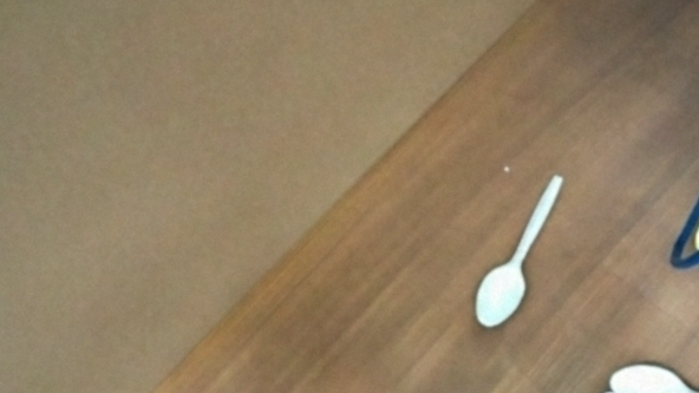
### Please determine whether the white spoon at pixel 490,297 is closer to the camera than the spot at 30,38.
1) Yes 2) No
2

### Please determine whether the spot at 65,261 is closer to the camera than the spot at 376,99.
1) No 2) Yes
2

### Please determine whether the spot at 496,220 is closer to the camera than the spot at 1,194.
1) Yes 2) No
2

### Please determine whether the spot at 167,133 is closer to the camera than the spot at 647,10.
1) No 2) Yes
2

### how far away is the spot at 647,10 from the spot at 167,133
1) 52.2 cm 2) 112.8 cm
1

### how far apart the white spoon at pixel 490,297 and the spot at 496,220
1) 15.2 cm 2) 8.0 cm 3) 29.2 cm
2

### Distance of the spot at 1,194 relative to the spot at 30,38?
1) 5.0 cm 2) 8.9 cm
2

